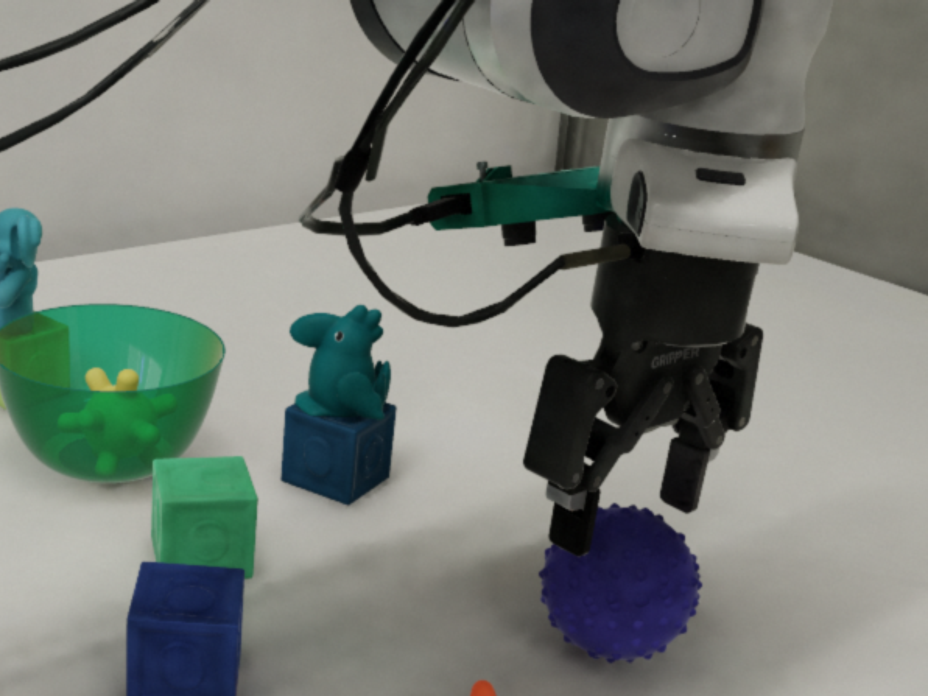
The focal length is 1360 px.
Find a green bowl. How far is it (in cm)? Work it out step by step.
Position in the image: (49, 360)
Edge pixels: (0, 393), (214, 393)
Size in pixels = 214 - 0 = 214 px
Actual size ≈ 13.3 cm
Distance from the camera = focal length * actual size / size in pixels = 1360 * 13.3 / 214 = 84.5 cm
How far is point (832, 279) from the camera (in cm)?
141.2
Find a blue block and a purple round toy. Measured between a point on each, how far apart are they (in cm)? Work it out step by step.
Blue block: pixel (207, 620), depth ≈ 65.2 cm
Purple round toy: pixel (637, 580), depth ≈ 69.5 cm
Gap in the image plane ≈ 21.6 cm
Depth gap = 69.5 - 65.2 = 4.3 cm
Straight-line distance = sqrt(gap in the image plane^2 + depth gap^2) = sqrt(21.6^2 + 4.3^2) = 22.0 cm
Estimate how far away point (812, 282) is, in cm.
139.7
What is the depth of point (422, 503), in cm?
89.4
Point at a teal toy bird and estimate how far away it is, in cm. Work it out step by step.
Position in the image: (337, 354)
Edge pixels: (337, 316), (344, 417)
Size in pixels = sqrt((344 - 337)^2 + (417 - 316)^2) = 101 px
Actual size ≈ 6.5 cm
Distance from the camera = focal length * actual size / size in pixels = 1360 * 6.5 / 101 = 87.5 cm
